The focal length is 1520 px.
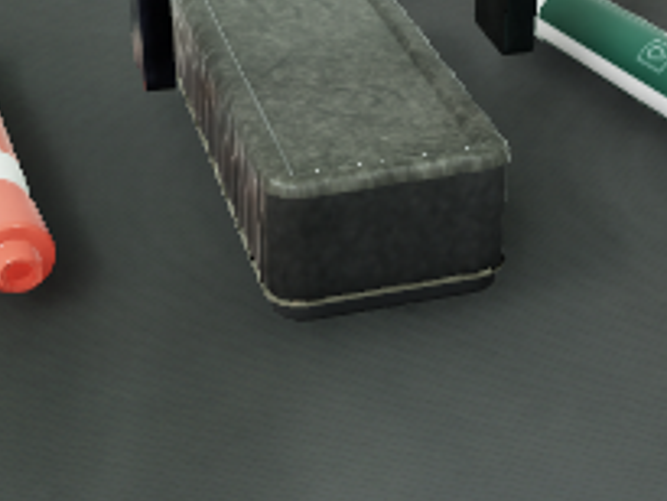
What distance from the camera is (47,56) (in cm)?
41.6

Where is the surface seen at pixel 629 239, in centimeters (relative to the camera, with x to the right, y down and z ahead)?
(6.3, -0.2, 32.8)

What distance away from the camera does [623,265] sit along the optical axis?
12.57 inches

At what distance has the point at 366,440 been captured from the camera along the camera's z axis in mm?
270

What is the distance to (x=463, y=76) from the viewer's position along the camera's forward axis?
399 millimetres

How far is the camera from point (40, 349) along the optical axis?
30.1 centimetres

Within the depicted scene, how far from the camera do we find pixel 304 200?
0.29m

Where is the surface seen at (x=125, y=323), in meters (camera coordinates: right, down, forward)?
(-0.042, 0.015, 0.307)

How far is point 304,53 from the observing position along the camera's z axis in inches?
13.36

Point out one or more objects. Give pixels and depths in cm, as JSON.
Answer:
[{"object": "dark grey eraser", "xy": [323, 76], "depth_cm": 32.9}]

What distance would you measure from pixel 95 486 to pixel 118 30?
19.5 cm

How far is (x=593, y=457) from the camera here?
263 mm
